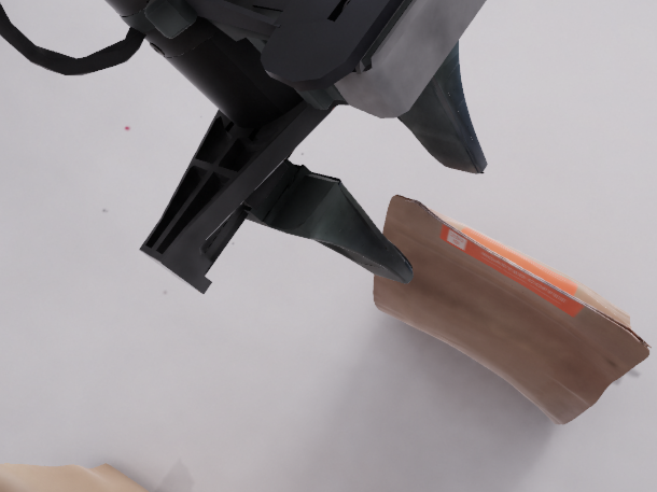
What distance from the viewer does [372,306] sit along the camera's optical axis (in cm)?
47.0

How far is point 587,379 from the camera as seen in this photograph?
1.073 feet

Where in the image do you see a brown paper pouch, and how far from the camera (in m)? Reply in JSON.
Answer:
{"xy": [465, 286], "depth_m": 0.338}

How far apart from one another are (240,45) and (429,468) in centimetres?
30.2

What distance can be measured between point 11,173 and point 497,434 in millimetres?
375

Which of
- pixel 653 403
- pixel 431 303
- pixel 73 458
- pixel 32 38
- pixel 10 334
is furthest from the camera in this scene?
pixel 32 38

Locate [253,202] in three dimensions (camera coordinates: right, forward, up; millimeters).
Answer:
(-25, 246, 14)

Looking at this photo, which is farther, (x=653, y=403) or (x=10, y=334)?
(x=10, y=334)

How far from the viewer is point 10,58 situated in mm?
560

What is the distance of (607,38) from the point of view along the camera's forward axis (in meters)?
0.507

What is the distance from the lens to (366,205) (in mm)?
491

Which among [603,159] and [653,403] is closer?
[653,403]

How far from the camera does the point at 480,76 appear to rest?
0.509 m

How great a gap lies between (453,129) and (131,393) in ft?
0.953

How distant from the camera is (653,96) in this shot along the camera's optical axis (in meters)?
0.490

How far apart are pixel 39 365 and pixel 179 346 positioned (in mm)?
95

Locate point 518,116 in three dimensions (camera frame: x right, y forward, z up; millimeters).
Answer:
(126, 497, 85)

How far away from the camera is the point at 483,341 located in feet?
1.163
